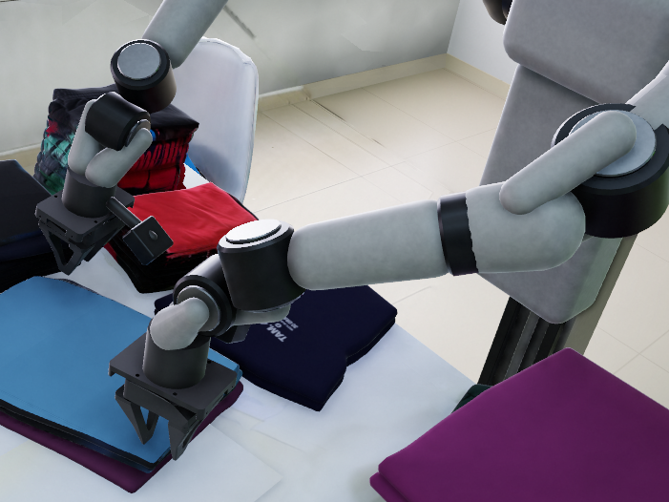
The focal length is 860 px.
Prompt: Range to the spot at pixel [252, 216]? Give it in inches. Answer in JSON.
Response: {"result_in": 47.2}

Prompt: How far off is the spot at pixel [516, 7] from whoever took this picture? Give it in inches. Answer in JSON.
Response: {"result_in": 35.7}

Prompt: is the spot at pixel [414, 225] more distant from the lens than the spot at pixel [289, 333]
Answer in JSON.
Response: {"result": false}

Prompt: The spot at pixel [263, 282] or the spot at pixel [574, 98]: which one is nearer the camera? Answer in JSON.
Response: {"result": "spot at pixel [263, 282]"}

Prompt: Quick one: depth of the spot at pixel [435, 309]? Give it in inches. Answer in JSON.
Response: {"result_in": 102.6}

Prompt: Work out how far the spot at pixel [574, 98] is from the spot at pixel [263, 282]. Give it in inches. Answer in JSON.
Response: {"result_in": 17.2}

